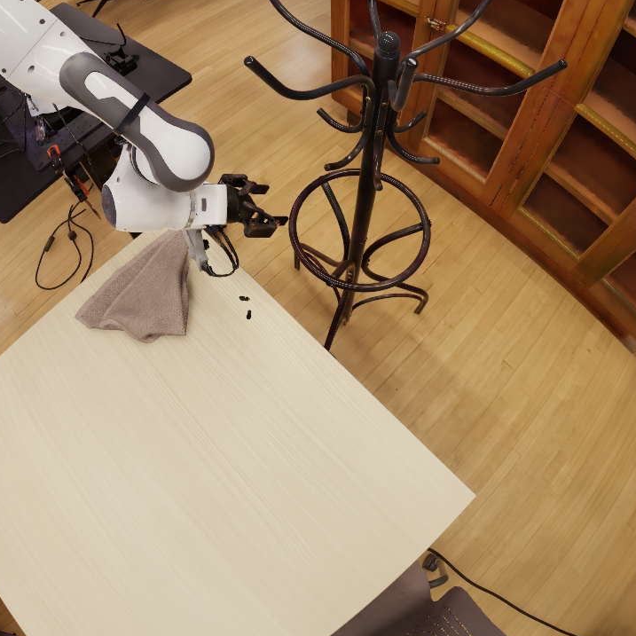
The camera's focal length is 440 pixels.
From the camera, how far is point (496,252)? It's 172.7 cm away.
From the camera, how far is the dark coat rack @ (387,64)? It's 53.5 cm away.
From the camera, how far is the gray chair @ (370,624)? It's 90.9 cm away.
